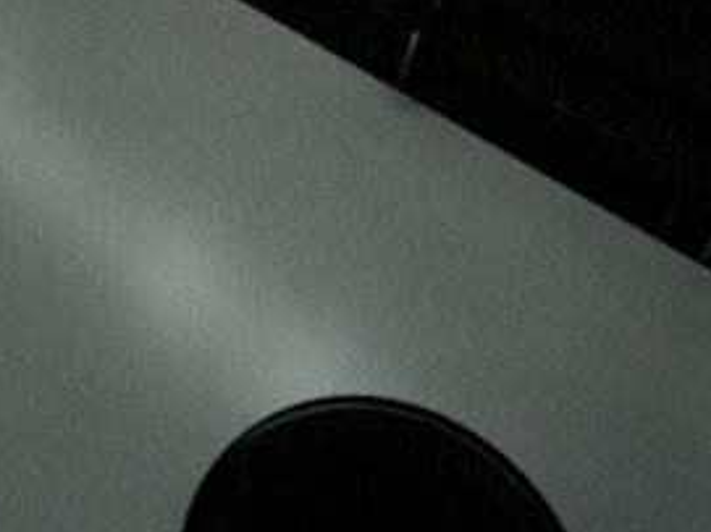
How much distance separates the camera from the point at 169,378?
1.075 ft

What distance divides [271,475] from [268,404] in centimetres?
10.1

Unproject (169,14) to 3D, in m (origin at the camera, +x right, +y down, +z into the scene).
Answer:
(-0.124, -0.166, 0.495)

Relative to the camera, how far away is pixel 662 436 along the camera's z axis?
361 millimetres

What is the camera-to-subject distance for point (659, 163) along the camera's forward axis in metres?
0.454

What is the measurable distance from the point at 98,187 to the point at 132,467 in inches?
6.17

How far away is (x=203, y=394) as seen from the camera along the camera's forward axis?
12.86 inches

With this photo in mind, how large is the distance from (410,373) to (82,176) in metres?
0.193

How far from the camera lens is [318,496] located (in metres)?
0.263

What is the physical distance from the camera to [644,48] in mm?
497

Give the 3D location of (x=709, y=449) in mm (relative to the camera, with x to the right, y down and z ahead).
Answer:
(142, 75, 362)

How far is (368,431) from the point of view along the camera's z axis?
23.2 centimetres

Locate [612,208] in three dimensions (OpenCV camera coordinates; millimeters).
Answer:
(198, -48, 678)

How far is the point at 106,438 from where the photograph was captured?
0.999 feet

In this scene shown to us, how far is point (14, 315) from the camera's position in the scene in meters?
0.331

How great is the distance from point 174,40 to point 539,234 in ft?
0.809
